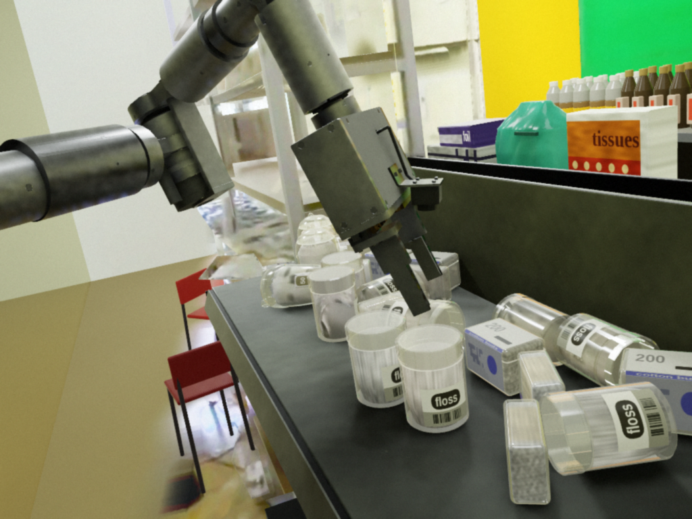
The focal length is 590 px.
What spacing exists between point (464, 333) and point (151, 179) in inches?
15.55

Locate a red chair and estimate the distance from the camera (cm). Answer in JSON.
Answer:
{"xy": [194, 365], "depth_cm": 232.3}

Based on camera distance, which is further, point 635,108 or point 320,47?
point 635,108

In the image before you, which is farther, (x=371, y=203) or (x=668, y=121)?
(x=668, y=121)

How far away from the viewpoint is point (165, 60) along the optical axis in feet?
2.170

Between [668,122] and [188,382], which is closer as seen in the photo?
[668,122]

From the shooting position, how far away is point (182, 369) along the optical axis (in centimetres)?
230.2

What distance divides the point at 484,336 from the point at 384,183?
22.8cm

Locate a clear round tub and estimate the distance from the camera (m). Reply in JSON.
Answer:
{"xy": [426, 392], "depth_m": 0.534}

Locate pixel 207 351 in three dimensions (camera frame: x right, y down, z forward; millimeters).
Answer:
(-547, 361, 2339)

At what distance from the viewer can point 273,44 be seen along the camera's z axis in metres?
0.485

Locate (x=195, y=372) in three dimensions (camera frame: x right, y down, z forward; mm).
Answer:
(-590, 442, 2330)

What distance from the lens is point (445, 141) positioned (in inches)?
42.60

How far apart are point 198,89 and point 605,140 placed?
0.495m

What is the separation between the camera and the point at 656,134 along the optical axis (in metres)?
0.679

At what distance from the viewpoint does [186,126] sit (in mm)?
709

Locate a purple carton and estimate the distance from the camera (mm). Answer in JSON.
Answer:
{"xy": [453, 138], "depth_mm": 1054}

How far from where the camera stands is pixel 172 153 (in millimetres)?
722

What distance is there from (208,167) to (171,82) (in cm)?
10.6

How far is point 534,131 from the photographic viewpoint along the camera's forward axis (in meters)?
0.844
